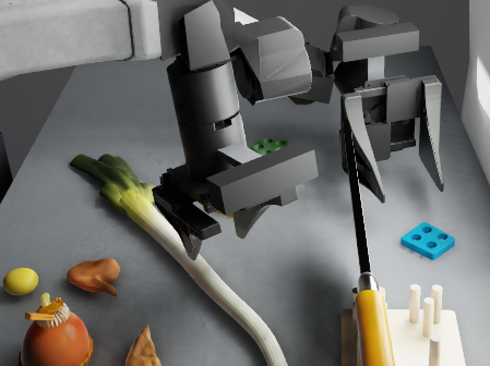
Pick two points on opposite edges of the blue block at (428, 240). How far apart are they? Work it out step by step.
True span: about 4.6 cm
Endpoints: (409, 231), (447, 250)
Apparent span = sqrt((447 - 409)^2 + (250 - 231)^2) = 42 px
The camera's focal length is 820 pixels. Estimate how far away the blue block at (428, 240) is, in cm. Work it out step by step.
Distance = focal length * true span / apparent span = 820 * 4.6 / 42 = 89.8 cm
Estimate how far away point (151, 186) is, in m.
0.99
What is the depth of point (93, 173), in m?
1.04
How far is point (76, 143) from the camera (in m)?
1.13
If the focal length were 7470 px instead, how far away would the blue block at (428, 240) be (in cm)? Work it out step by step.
Distance = focal length * true span / apparent span = 7470 * 4.6 / 42 = 818.1 cm
